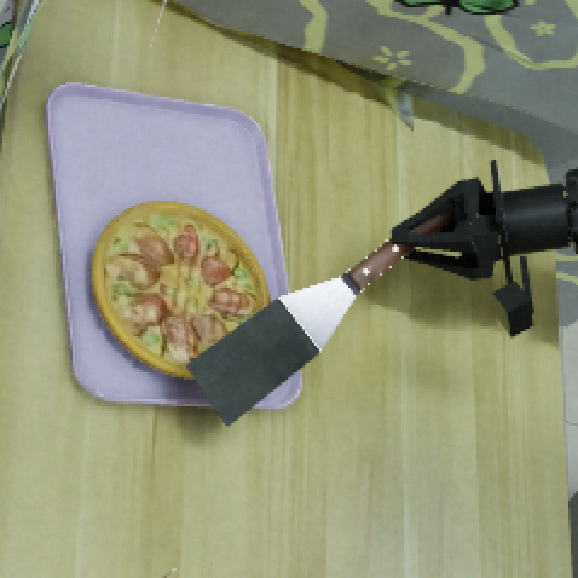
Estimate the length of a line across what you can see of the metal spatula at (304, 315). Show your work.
Physical size ≈ 5.5 cm
Edges: (289, 295), (326, 344)
Size in the image = √((326 - 289)² + (344 - 295)²) = 61 px
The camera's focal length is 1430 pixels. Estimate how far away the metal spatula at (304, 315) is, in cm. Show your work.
Distance from the camera = focal length · physical size / size in the image = 1430 · 5.5 / 61 = 128.9 cm
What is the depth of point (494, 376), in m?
1.43
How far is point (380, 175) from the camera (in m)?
1.44
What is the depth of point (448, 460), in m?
1.37
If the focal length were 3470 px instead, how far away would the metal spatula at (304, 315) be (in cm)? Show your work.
Distance from the camera = focal length · physical size / size in the image = 3470 · 5.5 / 61 = 312.9 cm
